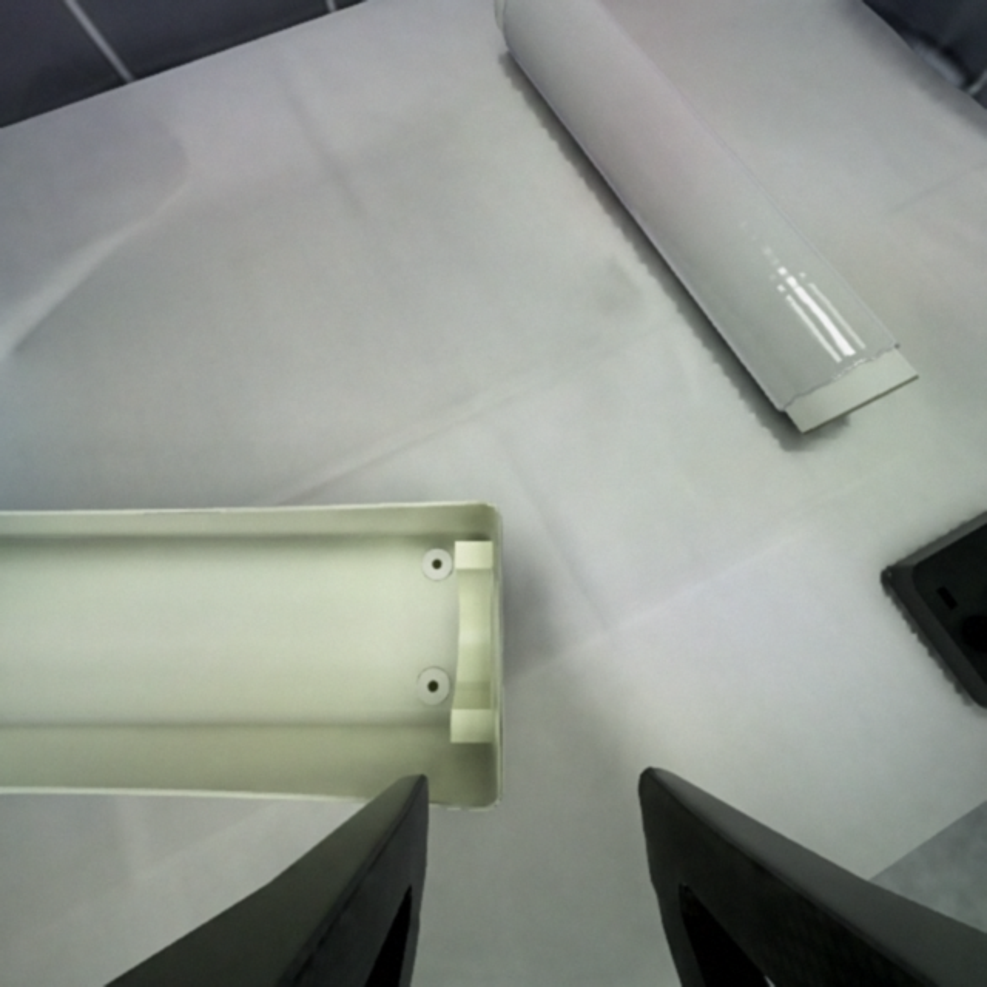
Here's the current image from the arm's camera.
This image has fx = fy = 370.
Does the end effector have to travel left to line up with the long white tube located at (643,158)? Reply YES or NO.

NO

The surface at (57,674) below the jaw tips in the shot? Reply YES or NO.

NO

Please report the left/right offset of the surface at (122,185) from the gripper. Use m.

left by 0.247m

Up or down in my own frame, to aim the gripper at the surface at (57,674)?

down

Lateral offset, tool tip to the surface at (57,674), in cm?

left by 20.0cm

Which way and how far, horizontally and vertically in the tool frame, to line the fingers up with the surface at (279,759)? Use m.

left by 0.078m, down by 0.031m

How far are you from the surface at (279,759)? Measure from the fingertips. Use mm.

101mm

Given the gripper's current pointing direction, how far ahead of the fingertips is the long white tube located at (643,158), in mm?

122mm

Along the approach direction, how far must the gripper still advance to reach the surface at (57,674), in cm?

9.9cm

